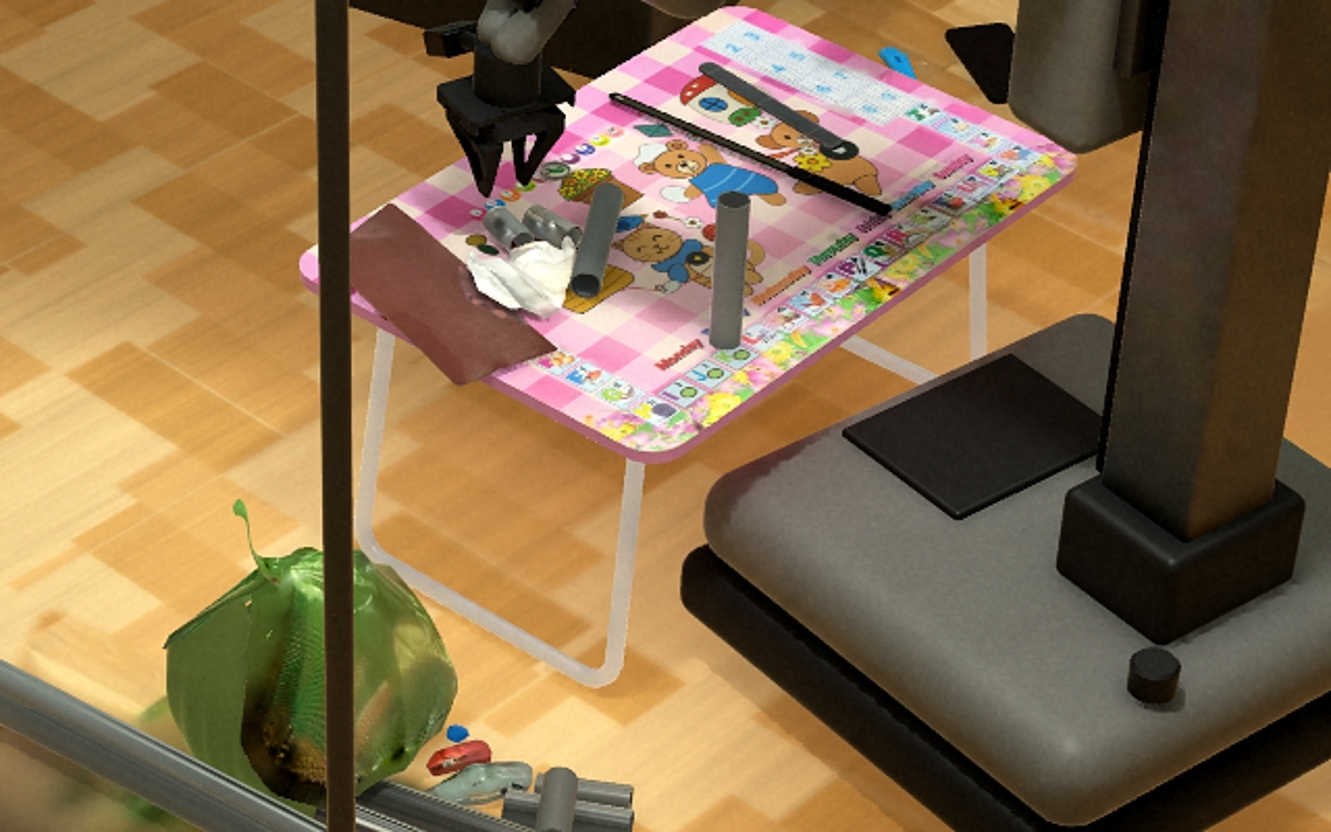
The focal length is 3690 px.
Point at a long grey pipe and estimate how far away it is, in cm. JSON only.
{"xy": [55, 722], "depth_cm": 304.1}
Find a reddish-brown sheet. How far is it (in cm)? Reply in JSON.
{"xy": [485, 338], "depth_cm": 305.1}
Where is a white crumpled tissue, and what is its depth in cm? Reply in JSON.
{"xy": [504, 281], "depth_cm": 310.4}
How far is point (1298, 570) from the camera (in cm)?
304.0
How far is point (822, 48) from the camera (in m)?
3.458
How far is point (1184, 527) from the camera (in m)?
2.917
